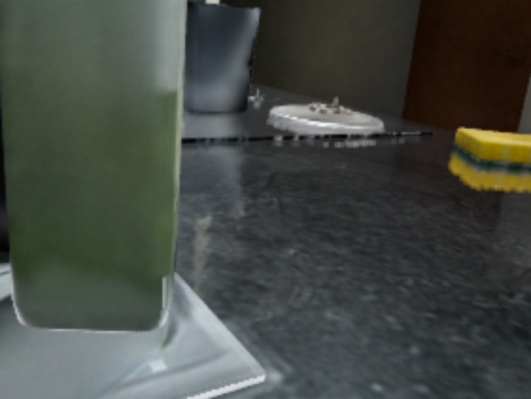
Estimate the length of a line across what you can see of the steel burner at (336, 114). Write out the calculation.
Actual span ≈ 12.5 cm
Edges: (272, 109), (377, 118)
Apparent span = √((377 − 272)² + (118 − 109)²) = 105 px
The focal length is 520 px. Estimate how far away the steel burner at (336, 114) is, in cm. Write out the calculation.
Distance = focal length × actual span ÷ apparent span = 520 × 12.5 ÷ 105 = 61.9 cm
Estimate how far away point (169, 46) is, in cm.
13.3
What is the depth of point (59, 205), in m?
0.141
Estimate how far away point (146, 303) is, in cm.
15.1
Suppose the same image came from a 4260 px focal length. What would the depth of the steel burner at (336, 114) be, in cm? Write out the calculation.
Distance = focal length × actual span ÷ apparent span = 4260 × 12.5 ÷ 105 = 507.1 cm
